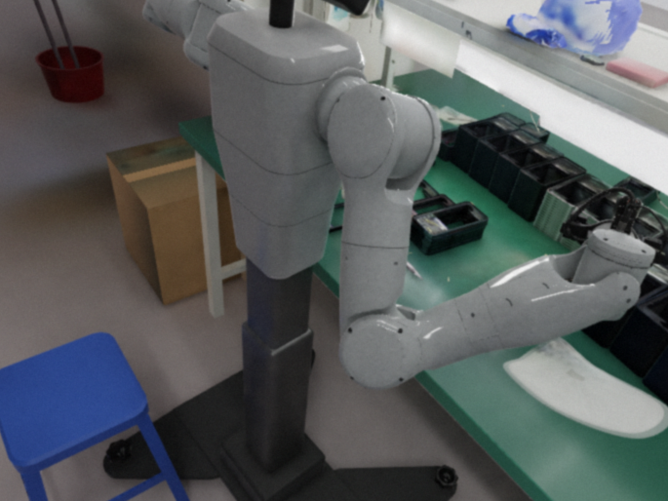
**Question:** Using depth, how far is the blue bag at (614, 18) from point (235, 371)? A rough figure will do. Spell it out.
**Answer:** one hundred forty-five centimetres

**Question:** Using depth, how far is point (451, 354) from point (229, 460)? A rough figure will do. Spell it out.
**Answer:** ninety-eight centimetres

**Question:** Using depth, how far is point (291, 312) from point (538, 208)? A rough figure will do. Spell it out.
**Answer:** sixty-seven centimetres

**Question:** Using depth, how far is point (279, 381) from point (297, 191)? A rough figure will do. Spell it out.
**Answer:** fifty-two centimetres

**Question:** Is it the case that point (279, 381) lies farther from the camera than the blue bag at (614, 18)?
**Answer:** yes

